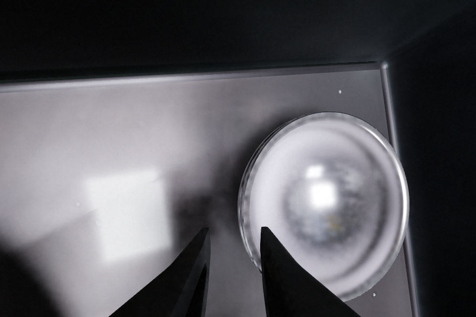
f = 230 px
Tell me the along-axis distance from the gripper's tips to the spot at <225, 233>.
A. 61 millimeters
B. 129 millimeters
A
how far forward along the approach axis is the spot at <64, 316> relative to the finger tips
14 millimeters
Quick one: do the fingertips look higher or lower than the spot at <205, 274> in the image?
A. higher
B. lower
A
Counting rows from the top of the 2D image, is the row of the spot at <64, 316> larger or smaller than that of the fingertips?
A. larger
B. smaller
A
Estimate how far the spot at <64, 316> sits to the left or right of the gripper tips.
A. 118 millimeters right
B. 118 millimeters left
B
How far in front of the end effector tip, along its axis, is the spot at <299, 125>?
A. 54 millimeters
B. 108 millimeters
A
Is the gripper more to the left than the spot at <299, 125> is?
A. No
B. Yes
B
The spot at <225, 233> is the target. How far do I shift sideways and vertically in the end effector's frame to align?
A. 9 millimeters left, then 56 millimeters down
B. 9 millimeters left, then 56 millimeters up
A
